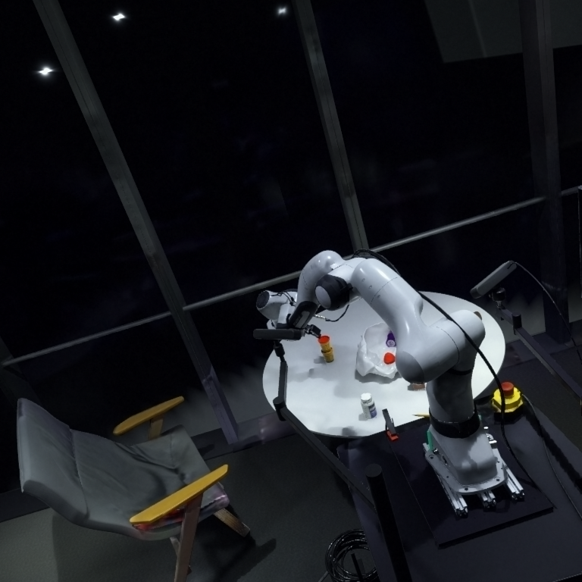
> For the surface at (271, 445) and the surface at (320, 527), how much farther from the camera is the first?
0.59m.
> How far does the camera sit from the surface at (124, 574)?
2.34m.
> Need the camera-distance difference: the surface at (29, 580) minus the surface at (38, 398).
-0.41m.
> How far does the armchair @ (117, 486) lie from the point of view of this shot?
2.12m.
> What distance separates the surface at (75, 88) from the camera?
2.12m.
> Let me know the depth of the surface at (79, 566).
2.46m.
